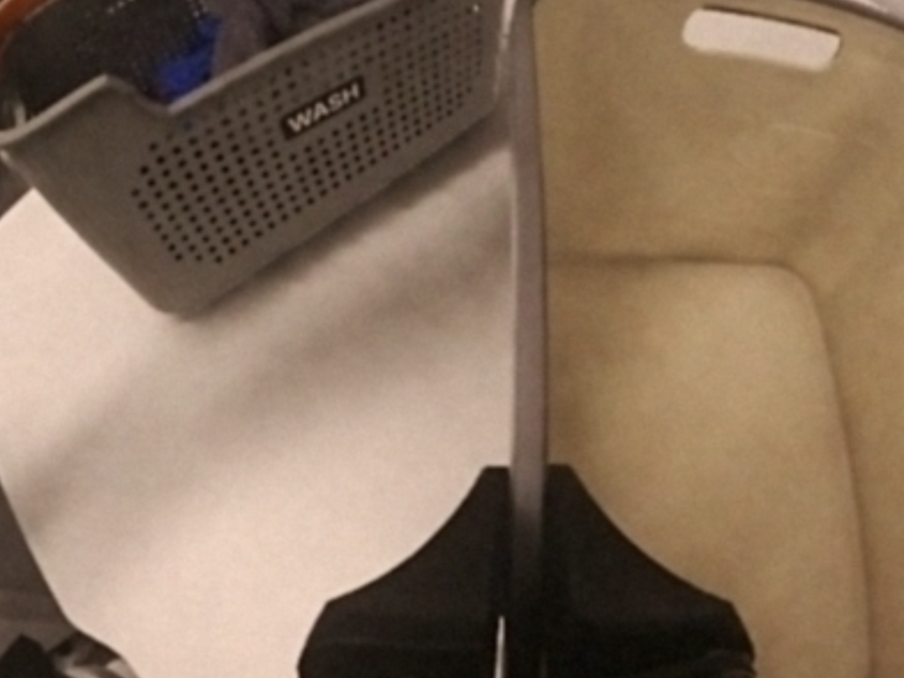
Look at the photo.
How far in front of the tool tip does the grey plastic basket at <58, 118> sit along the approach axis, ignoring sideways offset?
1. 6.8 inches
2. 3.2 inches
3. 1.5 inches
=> 2. 3.2 inches
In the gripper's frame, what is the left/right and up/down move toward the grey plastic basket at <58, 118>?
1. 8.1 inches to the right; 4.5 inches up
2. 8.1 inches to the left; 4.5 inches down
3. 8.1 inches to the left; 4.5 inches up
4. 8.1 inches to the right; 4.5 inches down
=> 3. 8.1 inches to the left; 4.5 inches up
